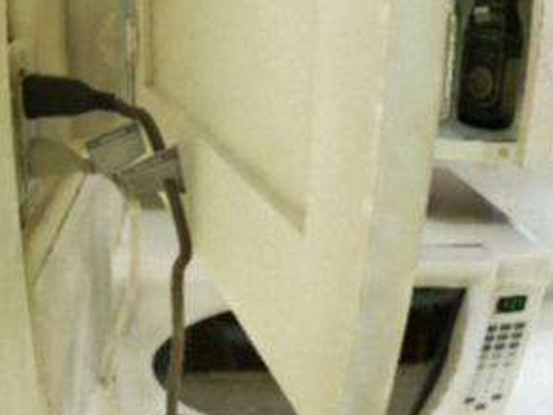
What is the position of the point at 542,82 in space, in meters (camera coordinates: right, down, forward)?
(0.274, -0.123, 0.581)

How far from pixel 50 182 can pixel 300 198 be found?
255mm

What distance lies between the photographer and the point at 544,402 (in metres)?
0.782

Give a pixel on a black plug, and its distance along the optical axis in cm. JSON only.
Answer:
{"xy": [57, 103], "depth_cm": 34.3}

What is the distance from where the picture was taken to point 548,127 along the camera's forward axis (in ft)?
1.969

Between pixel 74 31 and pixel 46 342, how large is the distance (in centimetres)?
28.6

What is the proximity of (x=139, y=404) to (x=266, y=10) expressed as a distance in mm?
454

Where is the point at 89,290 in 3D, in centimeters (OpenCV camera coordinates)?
(-17.3, 7.9, 55.1)

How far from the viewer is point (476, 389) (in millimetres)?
661

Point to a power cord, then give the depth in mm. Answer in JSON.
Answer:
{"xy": [180, 326], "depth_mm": 386}

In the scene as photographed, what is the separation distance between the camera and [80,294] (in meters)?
0.498

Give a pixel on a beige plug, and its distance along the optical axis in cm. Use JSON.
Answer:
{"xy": [50, 154], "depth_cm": 35.5}

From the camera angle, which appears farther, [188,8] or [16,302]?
[188,8]

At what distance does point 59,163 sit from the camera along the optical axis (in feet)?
1.176

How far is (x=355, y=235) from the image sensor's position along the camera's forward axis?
0.628 ft

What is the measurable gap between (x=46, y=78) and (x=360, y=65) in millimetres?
231

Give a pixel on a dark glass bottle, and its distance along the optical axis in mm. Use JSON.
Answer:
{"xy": [497, 25], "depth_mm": 619}

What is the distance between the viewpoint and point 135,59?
507 millimetres

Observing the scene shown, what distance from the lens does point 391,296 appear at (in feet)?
0.645
